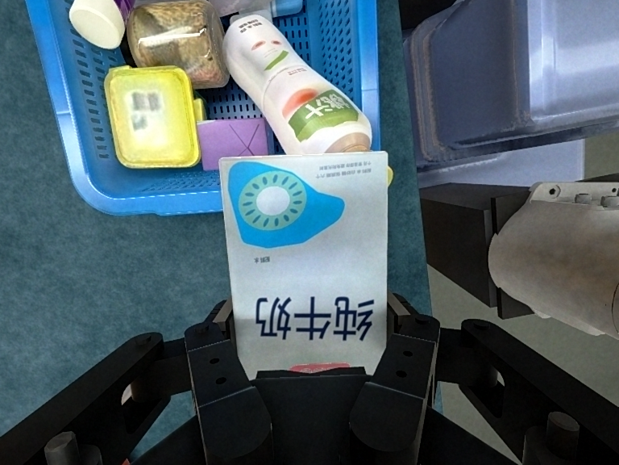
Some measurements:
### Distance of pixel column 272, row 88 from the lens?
Roughly 230mm

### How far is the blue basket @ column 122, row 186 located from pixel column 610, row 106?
Roughly 529mm

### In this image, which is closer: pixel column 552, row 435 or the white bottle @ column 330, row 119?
Pixel column 552, row 435

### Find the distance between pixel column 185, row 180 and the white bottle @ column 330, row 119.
Roughly 172mm

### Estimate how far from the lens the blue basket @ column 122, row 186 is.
Roughly 266mm

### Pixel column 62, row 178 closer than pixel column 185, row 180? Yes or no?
No

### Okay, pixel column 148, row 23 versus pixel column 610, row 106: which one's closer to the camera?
Pixel column 148, row 23

